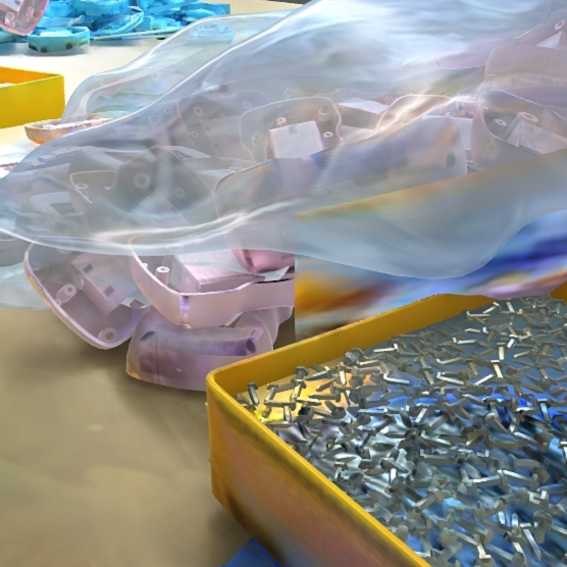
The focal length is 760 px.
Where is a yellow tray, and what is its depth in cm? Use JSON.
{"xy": [299, 533], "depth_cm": 18.0}
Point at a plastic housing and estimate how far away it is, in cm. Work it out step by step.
Pixel: (111, 328)
Endpoints: (67, 325), (90, 277)
Size in pixels = √((90 - 67)² + (325 - 277)²) = 53 px
Real size ≈ 2.2 cm
Distance = focal length · real size / size in pixels = 760 · 2.2 / 53 = 31.5 cm
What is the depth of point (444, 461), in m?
0.18
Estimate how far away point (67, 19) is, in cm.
121.6
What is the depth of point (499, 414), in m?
0.20
